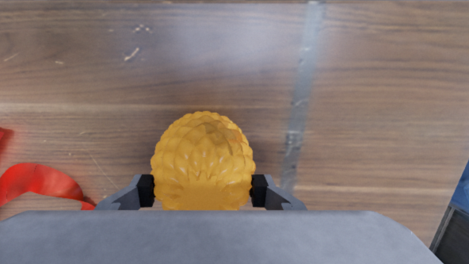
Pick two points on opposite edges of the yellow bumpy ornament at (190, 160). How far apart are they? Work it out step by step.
Actual span ≈ 7.7 cm
Endpoints: (150, 160), (252, 160)
Span in pixels = 252 − 150 = 102 px
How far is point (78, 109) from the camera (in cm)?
25.0
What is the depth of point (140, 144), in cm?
26.2
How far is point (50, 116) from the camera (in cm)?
25.3
